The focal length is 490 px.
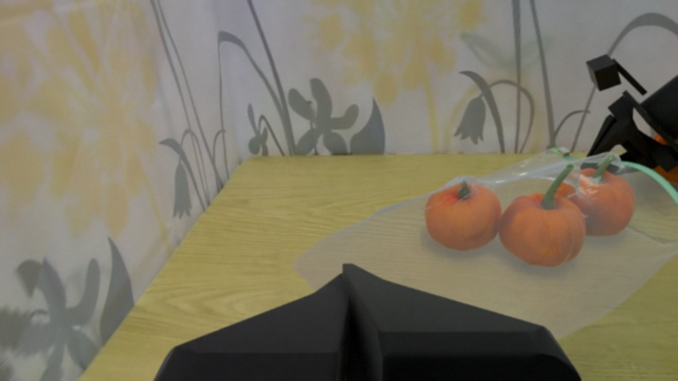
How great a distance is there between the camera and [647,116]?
0.526 metres

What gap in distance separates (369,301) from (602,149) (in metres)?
0.599

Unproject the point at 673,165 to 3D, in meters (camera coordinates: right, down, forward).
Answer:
(0.363, -0.027, 0.534)

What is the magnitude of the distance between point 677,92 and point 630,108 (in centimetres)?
5.0

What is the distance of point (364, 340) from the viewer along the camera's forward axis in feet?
0.213

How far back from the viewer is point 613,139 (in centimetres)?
56.5

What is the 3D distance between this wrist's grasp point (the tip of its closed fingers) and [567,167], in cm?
41.8

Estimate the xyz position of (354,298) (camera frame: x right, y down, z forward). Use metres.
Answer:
(0.002, 0.017, 0.079)

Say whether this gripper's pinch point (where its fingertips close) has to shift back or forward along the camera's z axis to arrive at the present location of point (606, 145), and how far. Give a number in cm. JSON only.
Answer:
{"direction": "forward", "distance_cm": 44.5}

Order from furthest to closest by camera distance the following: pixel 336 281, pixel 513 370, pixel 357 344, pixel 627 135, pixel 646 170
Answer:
pixel 627 135
pixel 646 170
pixel 336 281
pixel 357 344
pixel 513 370

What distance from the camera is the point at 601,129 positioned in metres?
0.592

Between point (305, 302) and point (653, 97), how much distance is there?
0.601 metres

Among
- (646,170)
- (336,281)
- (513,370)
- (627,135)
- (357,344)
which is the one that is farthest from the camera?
(627,135)

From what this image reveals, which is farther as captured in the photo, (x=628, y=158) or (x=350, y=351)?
(x=628, y=158)

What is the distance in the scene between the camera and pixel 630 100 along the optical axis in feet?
1.892

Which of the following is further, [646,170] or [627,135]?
[627,135]

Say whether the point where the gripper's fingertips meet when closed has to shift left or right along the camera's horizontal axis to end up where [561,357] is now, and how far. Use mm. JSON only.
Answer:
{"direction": "right", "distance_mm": 20}

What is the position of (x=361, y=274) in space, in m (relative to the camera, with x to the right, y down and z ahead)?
(0.005, 0.017, 0.099)

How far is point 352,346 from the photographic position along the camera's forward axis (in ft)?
0.360

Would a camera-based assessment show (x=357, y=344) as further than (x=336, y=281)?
No

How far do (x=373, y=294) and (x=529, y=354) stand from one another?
3.0 cm

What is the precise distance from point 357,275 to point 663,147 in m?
0.575

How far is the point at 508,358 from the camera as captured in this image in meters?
0.047

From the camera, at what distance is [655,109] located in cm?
54.1

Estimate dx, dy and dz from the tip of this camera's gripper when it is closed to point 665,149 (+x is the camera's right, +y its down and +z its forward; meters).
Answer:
(0.357, -0.071, 0.413)

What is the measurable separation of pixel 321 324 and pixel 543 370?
2.9 centimetres

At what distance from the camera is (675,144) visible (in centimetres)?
52.1
